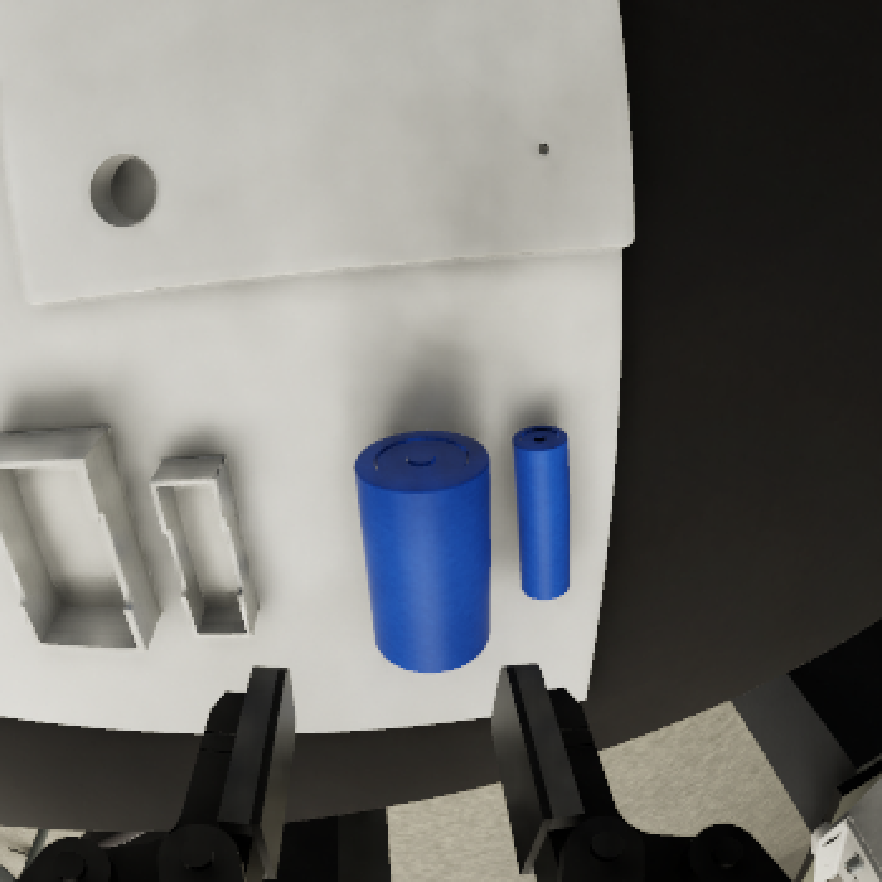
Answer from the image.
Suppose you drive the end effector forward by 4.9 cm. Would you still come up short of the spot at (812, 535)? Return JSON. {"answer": true}
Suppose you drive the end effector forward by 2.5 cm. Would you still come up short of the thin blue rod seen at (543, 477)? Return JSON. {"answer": true}
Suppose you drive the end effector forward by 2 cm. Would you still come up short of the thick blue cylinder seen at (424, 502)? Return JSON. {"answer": true}
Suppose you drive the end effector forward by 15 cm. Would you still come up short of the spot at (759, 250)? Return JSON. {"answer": false}
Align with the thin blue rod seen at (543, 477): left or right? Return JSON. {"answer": "right"}
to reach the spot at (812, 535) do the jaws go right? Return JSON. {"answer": true}
